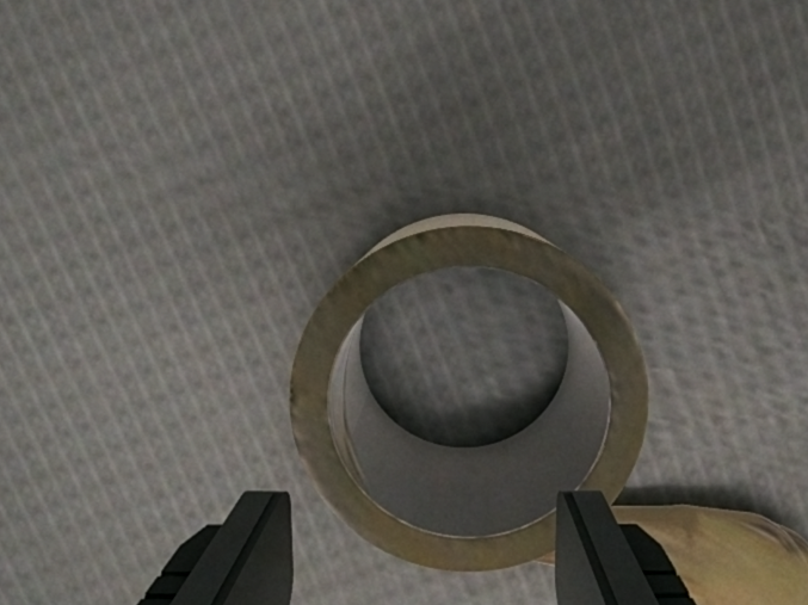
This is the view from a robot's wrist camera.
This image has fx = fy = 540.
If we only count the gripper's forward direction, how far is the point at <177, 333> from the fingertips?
It's 11.1 cm.
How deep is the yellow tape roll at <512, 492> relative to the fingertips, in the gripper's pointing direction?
Roughly 7.6 cm.
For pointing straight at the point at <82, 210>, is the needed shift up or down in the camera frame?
Up, toward the point at <82, 210>.
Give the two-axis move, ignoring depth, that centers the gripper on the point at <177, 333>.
9.6 cm to the left and 0.4 cm up, then it's aligned.
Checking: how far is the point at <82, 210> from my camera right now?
The camera is 19.6 cm from the point at <82, 210>.
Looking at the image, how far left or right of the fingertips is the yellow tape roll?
2.5 cm to the right.
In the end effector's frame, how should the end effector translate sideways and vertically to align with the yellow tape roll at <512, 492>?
The sideways and vertical offset from the gripper's axis to the yellow tape roll at <512, 492> is 2.5 cm to the right and 3.7 cm down.
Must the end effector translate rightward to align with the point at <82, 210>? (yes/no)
No
